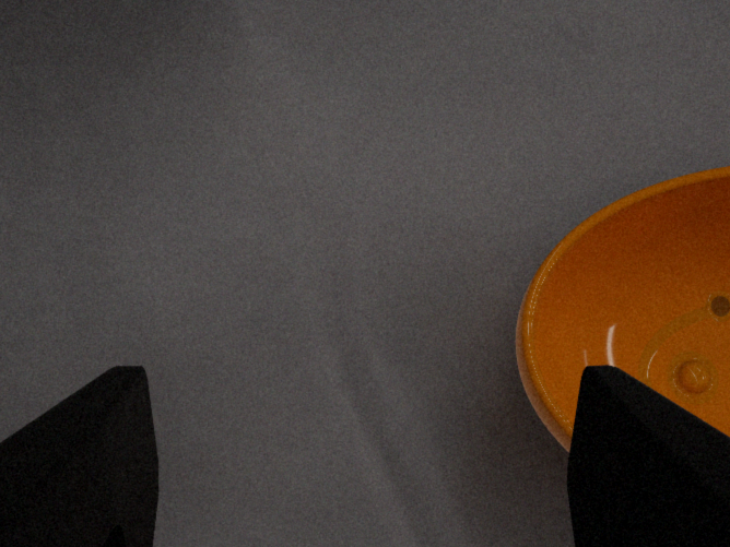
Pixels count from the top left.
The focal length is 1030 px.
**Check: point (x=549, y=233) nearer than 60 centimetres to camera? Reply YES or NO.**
YES.

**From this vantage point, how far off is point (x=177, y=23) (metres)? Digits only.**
0.264

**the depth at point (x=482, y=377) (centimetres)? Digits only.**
24.4

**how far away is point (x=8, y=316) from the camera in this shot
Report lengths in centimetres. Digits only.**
23.7

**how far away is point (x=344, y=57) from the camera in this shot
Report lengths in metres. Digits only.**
0.266

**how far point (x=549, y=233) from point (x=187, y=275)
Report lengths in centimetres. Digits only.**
8.9

